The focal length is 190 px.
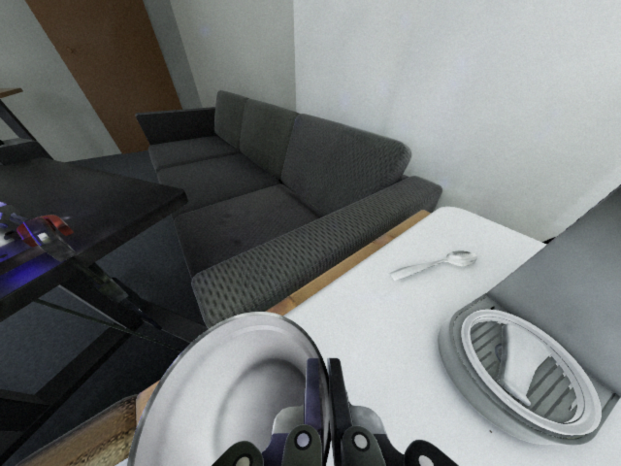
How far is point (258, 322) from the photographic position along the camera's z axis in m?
0.13

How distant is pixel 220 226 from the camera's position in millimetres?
721

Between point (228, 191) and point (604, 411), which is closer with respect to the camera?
point (604, 411)

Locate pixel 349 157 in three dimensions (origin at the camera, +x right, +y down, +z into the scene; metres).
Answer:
(0.137, -0.262, 0.649)

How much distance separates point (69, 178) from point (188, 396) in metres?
0.56

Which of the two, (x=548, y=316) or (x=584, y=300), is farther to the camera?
(x=548, y=316)

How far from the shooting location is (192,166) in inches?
45.15

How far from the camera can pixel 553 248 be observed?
0.17 m

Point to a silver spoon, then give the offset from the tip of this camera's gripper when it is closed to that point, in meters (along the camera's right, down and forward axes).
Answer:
(459,259), offset (0.238, -0.037, 0.201)

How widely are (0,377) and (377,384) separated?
1.43 meters

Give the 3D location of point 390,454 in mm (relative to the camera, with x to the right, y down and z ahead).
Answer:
(27, 74, 62)

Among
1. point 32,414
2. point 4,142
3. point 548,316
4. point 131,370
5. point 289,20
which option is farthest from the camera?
point 289,20

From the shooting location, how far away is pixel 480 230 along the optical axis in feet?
1.20

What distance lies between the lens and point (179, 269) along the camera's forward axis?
111.0cm

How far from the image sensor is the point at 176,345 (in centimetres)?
81.0

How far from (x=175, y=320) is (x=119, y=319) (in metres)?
0.18

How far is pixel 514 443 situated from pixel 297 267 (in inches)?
11.96

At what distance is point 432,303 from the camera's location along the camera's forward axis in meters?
0.25
